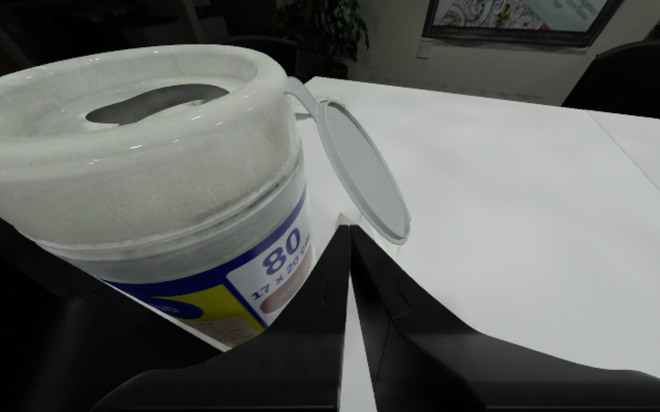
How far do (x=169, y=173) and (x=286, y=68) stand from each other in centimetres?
112.6

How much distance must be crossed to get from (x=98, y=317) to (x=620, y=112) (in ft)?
5.895

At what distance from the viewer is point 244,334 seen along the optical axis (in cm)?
13.6

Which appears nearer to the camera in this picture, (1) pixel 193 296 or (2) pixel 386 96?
(1) pixel 193 296

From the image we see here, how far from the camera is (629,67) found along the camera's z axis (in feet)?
2.464

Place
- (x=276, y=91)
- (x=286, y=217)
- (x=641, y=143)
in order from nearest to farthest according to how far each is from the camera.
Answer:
(x=276, y=91) < (x=286, y=217) < (x=641, y=143)

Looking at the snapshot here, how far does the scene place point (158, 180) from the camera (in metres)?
0.052

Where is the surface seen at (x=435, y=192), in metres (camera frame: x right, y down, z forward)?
(0.169, -0.022, 0.341)

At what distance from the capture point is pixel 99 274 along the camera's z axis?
0.234 ft

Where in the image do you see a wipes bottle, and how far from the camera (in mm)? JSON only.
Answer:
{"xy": [277, 255], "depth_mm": 101}

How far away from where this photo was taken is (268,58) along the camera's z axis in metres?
0.088

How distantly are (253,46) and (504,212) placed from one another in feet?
3.444

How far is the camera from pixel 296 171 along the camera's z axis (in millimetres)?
92

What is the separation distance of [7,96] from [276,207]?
0.311 ft

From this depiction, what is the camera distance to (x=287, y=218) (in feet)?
0.310

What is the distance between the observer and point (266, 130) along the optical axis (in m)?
0.068

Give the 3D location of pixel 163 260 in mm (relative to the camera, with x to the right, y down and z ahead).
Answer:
(-52, 17, 67)

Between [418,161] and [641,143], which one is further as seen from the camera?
[641,143]
